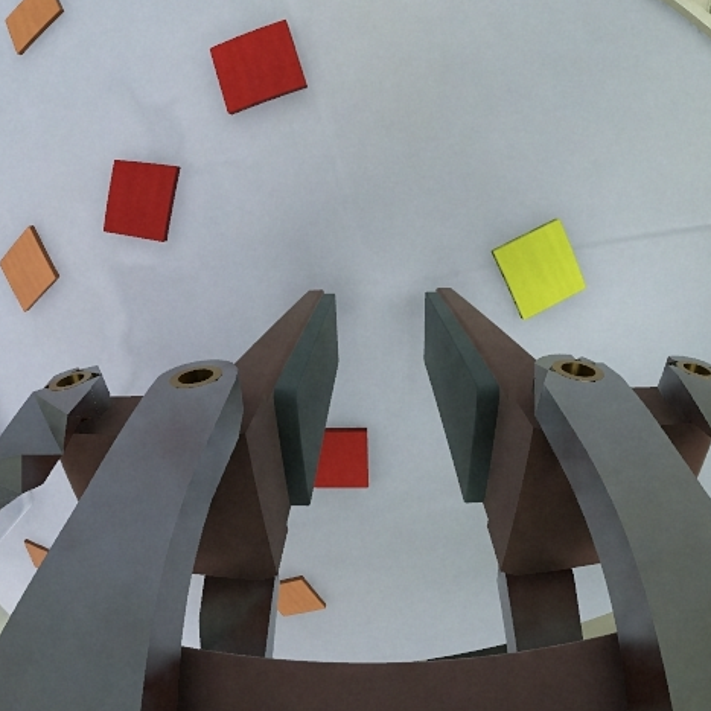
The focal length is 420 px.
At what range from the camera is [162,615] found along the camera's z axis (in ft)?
0.054

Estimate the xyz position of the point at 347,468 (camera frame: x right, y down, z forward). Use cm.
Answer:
(-0.3, 4.2, 15.4)

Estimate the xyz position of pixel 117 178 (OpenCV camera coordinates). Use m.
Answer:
(-0.081, -0.062, 0.120)

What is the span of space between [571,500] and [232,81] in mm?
138

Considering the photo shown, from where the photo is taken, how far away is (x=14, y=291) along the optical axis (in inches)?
5.27

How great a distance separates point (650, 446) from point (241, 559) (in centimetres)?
4.6

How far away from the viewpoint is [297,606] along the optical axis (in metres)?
0.186

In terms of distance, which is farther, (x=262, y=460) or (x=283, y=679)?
(x=262, y=460)

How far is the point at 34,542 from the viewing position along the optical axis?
0.626 ft

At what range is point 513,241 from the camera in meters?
0.123

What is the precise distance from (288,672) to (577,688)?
15 mm

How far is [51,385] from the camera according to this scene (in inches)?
1.68

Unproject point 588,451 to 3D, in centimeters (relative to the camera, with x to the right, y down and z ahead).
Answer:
(1.7, 0.7, 2.7)

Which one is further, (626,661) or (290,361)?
(290,361)

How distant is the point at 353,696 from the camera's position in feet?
0.052

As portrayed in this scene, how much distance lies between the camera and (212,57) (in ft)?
0.346

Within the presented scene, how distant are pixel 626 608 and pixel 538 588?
0.033 metres

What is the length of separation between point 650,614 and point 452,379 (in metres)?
0.056

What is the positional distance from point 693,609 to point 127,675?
0.027 metres

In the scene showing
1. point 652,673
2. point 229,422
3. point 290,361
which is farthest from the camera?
point 290,361

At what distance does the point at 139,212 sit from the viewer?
0.124m

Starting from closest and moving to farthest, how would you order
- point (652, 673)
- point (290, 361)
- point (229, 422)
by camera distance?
point (652, 673) → point (229, 422) → point (290, 361)

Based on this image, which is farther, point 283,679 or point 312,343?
point 312,343
